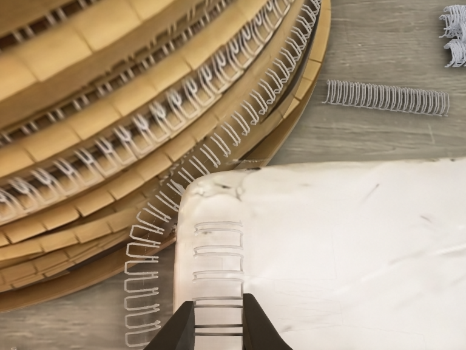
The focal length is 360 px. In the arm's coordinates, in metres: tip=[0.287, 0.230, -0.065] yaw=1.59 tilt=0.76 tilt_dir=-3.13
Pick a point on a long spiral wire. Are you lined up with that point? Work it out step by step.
Long spiral wire: pixel (156, 322)
Where the gripper would land if lowered vertically: (220, 312)
Gap right in the image ≈ -0.034 m
Gap up in the image ≈ -0.004 m
Image right, in the arm's axes = (cos(yaw), sin(yaw)) = (cos(1.59), sin(1.59)) = (-0.019, 1.000)
Image up, in the arm's axes = (-sin(yaw), cos(yaw)) = (-1.000, -0.019)
Move = gap right × image right + gap up × image up = -0.034 × (-0.019, 1.000) + (-0.004) × (-1.000, -0.019) = (0.005, -0.034) m
New position = tip + move = (0.287, 0.230) + (0.005, -0.034) = (0.292, 0.196) m
Distance to move = √(0.005² + (-0.034)²) = 0.034 m
Lined up (within 0.02 m)? 0.034 ≥ 0.02, so no
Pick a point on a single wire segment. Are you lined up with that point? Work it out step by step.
Single wire segment: pixel (411, 91)
Where the gripper would land if lowered vertically: (220, 312)
Gap right in the image ≈ 0.131 m
Gap up in the image ≈ 0.147 m
Image right, in the arm's axes = (cos(yaw), sin(yaw)) = (cos(1.59), sin(1.59)) = (-0.019, 1.000)
Image up, in the arm's axes = (-sin(yaw), cos(yaw)) = (-1.000, -0.019)
Move = gap right × image right + gap up × image up = 0.131 × (-0.019, 1.000) + 0.147 × (-1.000, -0.019) = (-0.149, 0.128) m
New position = tip + move = (0.287, 0.230) + (-0.149, 0.128) = (0.138, 0.358) m
Distance to move = √((-0.149)² + 0.128²) = 0.196 m
Lined up (within 0.02 m)? 0.196 ≥ 0.02, so no
